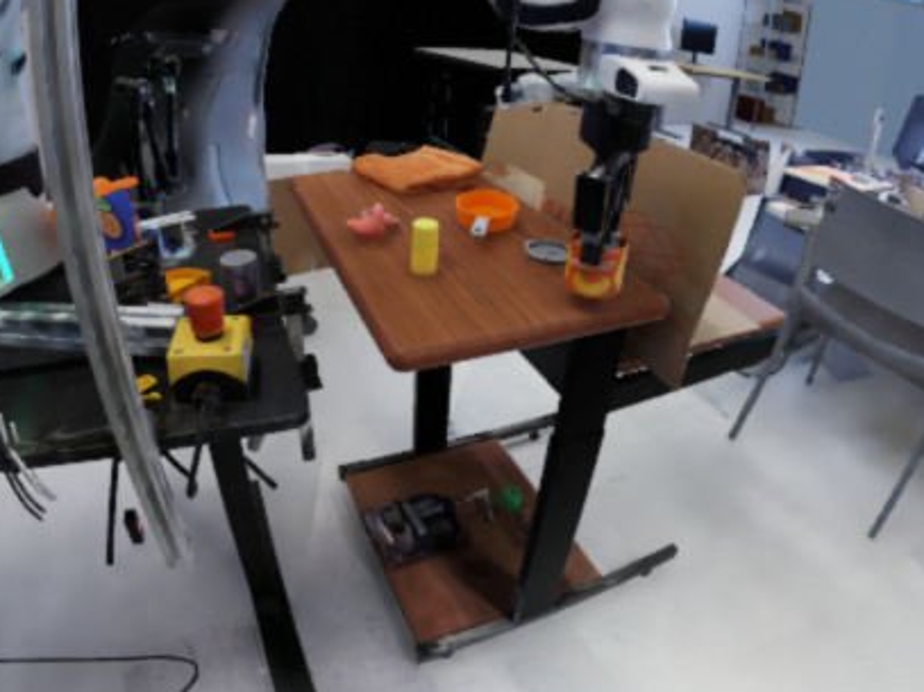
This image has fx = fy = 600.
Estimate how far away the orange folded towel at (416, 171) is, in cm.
103.9
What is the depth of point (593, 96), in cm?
54.5
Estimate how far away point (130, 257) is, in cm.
71.7
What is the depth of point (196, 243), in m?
0.828
